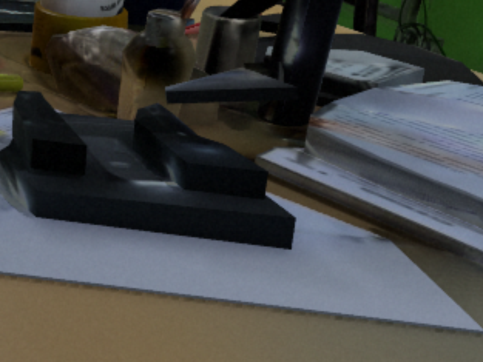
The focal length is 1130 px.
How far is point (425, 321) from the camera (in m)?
0.598
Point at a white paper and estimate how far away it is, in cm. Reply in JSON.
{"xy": [383, 273], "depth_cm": 64.7}
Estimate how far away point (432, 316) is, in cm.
60.4
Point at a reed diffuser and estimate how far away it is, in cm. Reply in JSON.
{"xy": [165, 60], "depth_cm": 80.9}
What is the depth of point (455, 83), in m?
0.961
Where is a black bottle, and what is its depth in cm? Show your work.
Pixel: (309, 8)
Opposite edges: (276, 34), (329, 48)
Size in pixels = sqrt((329 - 276)^2 + (48 - 34)^2) = 55 px
Actual size ≈ 4.2 cm
Depth = focal length * actual size / size in pixels = 1130 * 4.2 / 55 = 86.3 cm
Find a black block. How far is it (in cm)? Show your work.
Pixel: (45, 157)
Opposite edges: (3, 148), (266, 182)
Size in pixels = sqrt((266 - 3)^2 + (182 - 148)^2) = 265 px
Actual size ≈ 16.7 cm
Depth = focal length * actual size / size in pixels = 1130 * 16.7 / 265 = 71.2 cm
